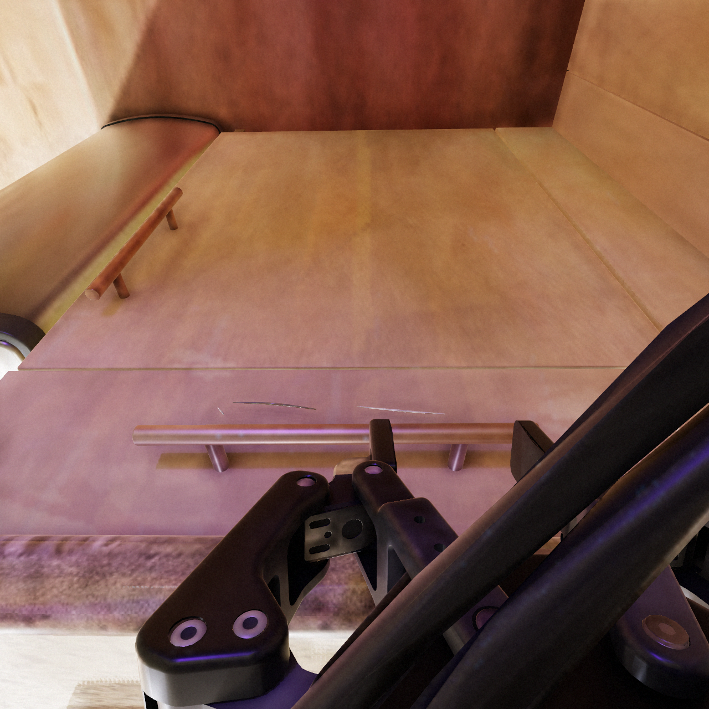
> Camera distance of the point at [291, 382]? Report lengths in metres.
0.283 metres
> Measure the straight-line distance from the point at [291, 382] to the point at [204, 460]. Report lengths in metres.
0.073 metres
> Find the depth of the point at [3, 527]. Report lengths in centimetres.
21.2 centimetres
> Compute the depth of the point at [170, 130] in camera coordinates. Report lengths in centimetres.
74.4 centimetres
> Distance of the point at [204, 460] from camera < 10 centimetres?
No
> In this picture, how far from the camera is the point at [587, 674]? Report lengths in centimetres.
6.4 centimetres
